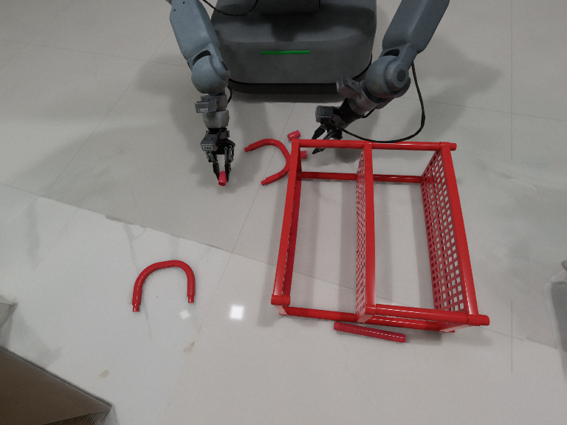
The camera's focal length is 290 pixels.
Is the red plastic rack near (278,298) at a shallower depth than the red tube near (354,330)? Yes
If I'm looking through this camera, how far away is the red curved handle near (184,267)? 33.0 inches
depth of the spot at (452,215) 26.1 inches
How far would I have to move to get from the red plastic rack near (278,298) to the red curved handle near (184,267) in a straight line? 13.9 inches
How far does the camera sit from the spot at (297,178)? 37.4 inches
